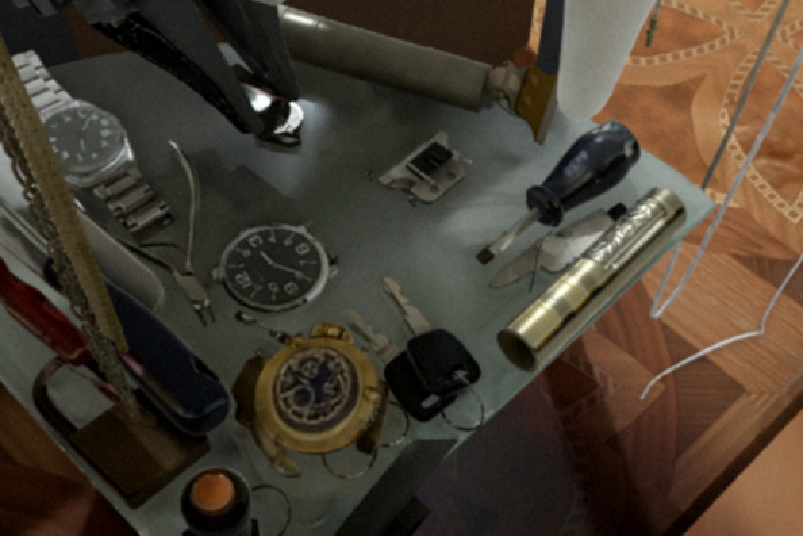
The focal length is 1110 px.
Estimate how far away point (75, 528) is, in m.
1.14
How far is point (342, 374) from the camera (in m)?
0.44
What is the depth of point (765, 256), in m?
1.44
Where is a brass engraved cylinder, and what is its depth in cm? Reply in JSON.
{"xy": [633, 249], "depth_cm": 47.6}
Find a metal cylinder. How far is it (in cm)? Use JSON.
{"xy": [445, 76], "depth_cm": 51.5}
